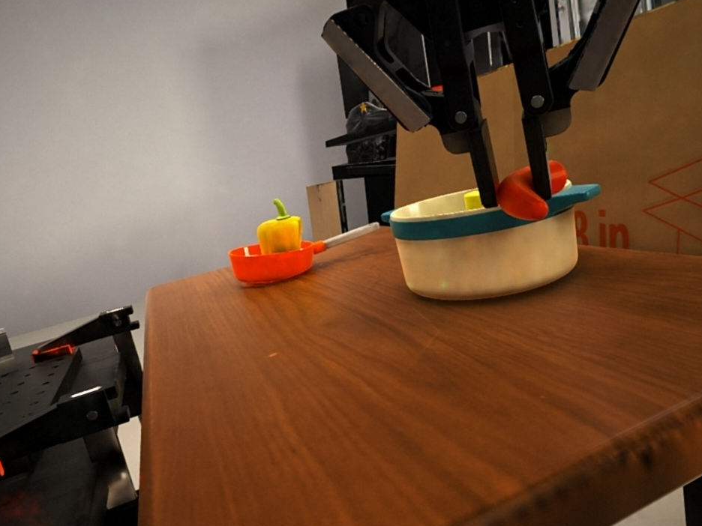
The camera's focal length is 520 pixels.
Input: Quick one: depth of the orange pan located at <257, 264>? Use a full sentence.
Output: The orange pan located at <257, 264> lies at roughly 50.0 centimeters from the camera.
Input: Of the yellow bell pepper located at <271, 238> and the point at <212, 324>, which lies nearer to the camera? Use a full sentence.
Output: Of the yellow bell pepper located at <271, 238> and the point at <212, 324>, the camera is closer to the point at <212, 324>.
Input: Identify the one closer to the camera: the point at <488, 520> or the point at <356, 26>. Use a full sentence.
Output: Out of the point at <488, 520> and the point at <356, 26>, closest to the camera is the point at <488, 520>.
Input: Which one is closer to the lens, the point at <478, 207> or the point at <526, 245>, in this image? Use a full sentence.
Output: Measured from the camera, the closer of the point at <478, 207> and the point at <526, 245> is the point at <526, 245>.
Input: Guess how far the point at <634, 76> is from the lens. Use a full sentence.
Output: The distance from the camera to the point at <634, 76> comes out to 38.1 centimeters.
